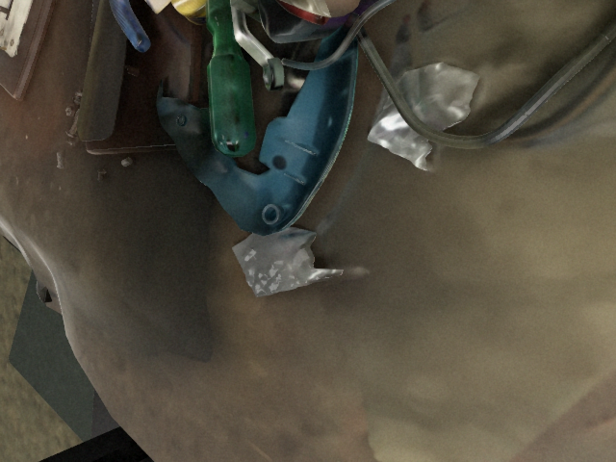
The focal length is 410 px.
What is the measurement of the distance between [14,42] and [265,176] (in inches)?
13.53

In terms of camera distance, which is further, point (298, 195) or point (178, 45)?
point (178, 45)

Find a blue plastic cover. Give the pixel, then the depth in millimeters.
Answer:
[320, 120], 241 millimeters

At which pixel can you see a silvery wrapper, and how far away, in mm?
[295, 269], 245 mm

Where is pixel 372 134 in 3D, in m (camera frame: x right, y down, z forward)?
(0.035, -0.053, 0.226)

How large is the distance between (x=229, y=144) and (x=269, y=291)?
9.3 cm

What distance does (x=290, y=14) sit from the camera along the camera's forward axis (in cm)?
22.4

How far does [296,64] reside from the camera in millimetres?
247

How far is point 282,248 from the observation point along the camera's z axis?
251 millimetres

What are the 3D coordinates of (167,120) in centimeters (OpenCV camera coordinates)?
(-10.0, -7.9, 29.4)

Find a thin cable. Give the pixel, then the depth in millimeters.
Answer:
(606,37), 167 millimeters

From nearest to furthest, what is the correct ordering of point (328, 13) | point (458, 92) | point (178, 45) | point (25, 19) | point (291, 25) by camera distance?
point (328, 13)
point (458, 92)
point (291, 25)
point (178, 45)
point (25, 19)

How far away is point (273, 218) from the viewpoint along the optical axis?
253 millimetres

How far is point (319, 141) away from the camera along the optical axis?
9.53 inches

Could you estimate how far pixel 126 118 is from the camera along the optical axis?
0.33 meters

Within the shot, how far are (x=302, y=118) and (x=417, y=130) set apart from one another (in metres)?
0.07

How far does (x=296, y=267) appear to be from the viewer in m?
0.24

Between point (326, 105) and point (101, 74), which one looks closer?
point (326, 105)

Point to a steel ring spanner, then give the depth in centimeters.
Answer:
[248,41], 24.4 centimeters

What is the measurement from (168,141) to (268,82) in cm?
9.1

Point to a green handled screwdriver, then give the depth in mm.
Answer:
(228, 135), 247 mm

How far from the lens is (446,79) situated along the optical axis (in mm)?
208

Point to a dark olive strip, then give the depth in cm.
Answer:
[96,107], 32.2 cm
